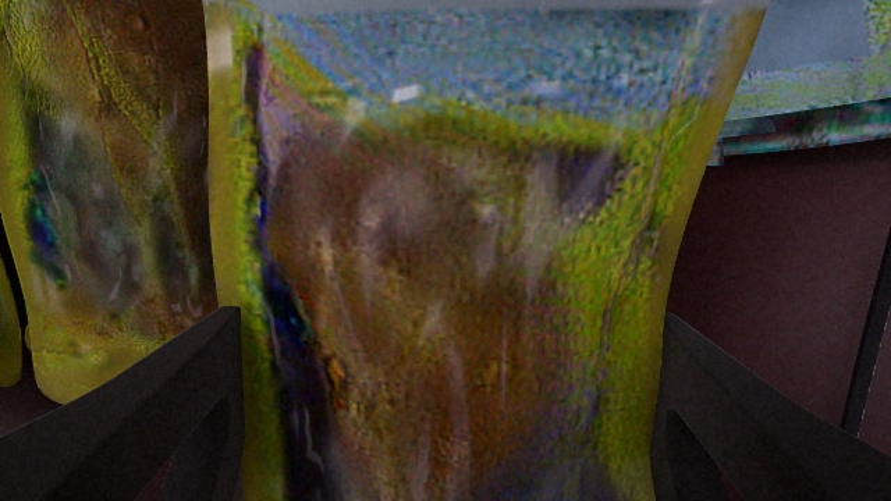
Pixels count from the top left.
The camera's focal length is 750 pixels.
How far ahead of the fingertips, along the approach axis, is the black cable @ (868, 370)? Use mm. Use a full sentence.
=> Ignoring sideways offset, the black cable @ (868, 370) is ahead of the fingertips along the approach axis by 39 mm.
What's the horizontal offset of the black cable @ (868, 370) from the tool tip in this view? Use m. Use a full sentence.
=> I need to move sideways to line up with the black cable @ (868, 370), and the move is 0.097 m right.
